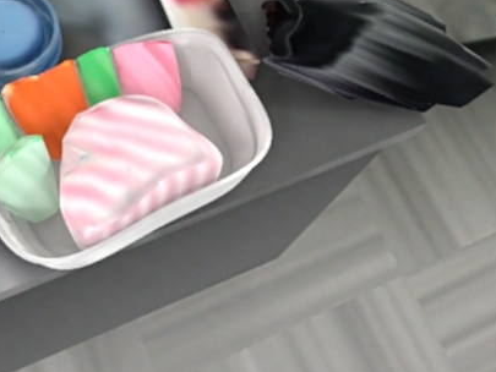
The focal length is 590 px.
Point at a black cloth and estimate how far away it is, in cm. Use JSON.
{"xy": [365, 66], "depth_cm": 50.2}
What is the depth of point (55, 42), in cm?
49.5
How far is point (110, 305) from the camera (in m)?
0.75
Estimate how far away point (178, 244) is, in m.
0.59
